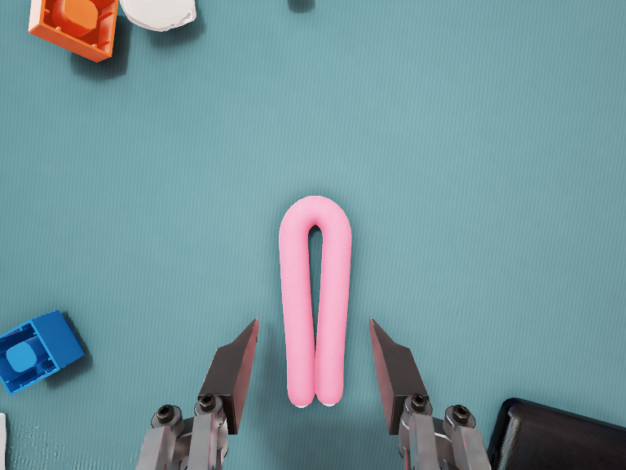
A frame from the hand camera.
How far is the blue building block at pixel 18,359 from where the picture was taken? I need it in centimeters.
17.5 cm

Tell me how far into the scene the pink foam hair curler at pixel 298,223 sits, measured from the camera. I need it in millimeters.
178 mm

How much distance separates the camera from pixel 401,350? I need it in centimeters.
13.9 cm

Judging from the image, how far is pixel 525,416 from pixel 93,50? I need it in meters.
0.322 m

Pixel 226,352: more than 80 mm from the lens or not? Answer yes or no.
Yes

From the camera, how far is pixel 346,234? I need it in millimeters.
180 mm

